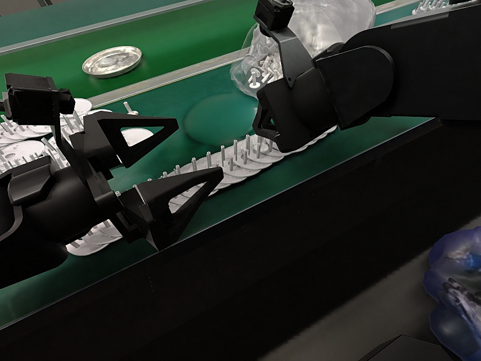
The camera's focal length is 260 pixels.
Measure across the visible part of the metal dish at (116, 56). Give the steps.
Actual span ≈ 13.1 cm
Opposite edges: (82, 69), (141, 54)
Span in pixels = √((141 - 82)² + (69 - 54)²) = 61 px
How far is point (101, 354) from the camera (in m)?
0.878
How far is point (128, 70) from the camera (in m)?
0.571
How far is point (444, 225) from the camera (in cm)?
107.1
